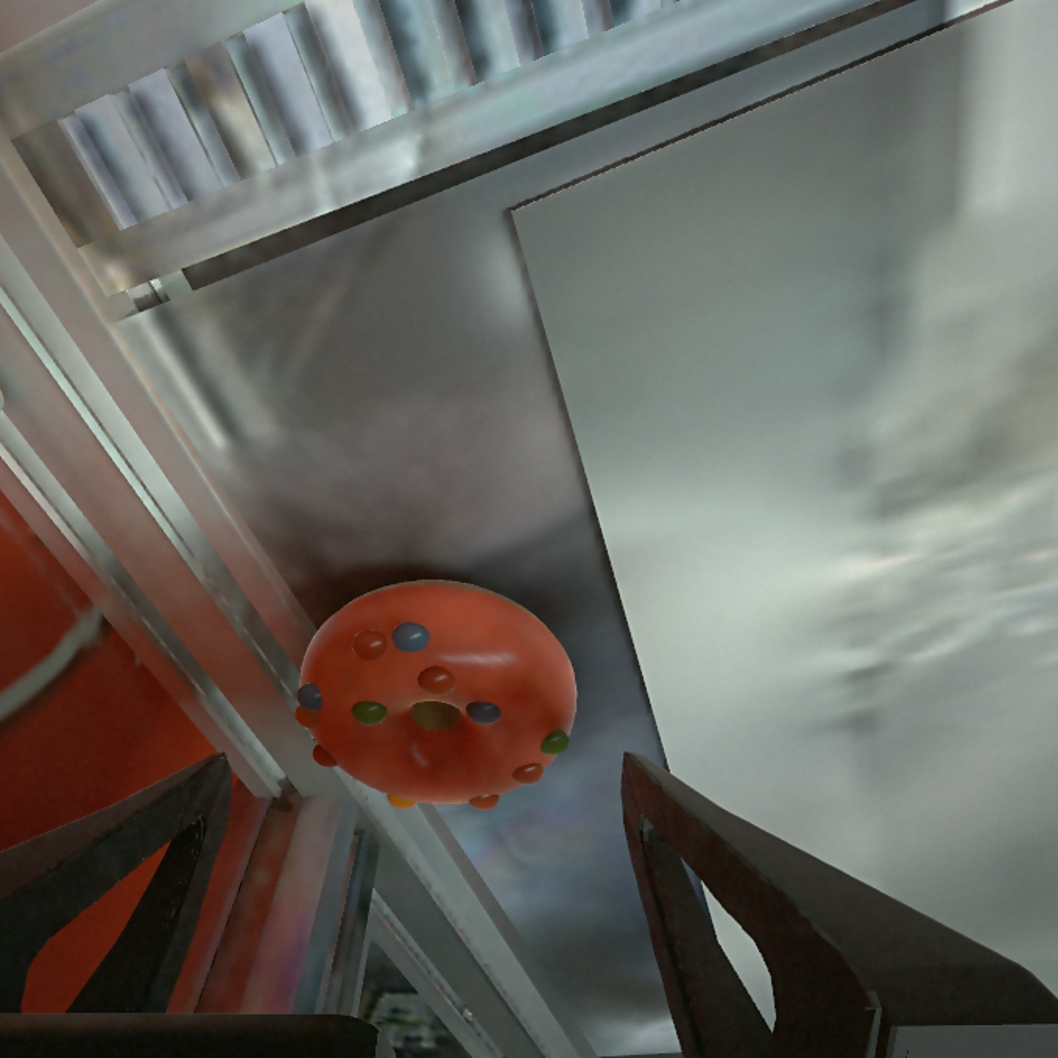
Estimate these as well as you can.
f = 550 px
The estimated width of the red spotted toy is 2.5 inches.
